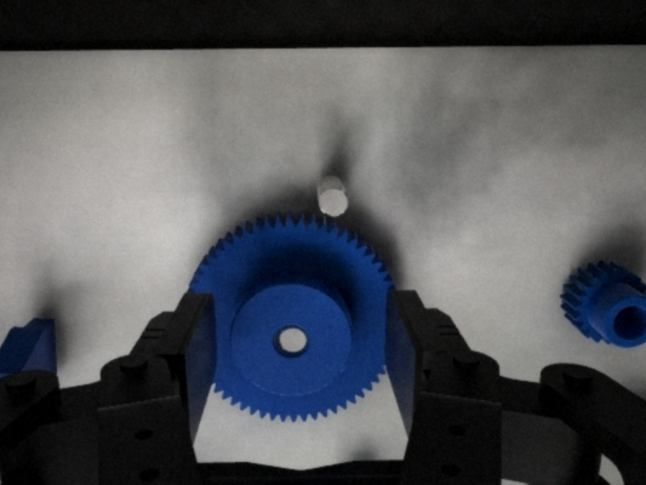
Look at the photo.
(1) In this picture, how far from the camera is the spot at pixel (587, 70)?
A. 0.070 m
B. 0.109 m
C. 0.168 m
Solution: C.
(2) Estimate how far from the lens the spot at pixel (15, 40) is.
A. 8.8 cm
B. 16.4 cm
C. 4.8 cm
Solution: B.
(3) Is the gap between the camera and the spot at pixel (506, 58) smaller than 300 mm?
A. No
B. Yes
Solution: B.
